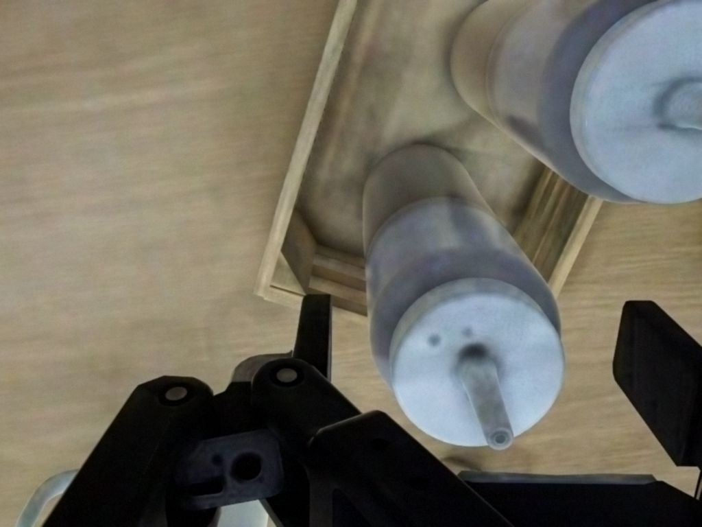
I'd like the distance from the camera to the spot at pixel (564,280).
Answer:
245 mm
How far away from the viewer does the spot at pixel (304,318) sit?
Answer:
143 mm
how far is the spot at pixel (174,517) from the spot at pixel (564,280) in real life
Answer:
175 mm
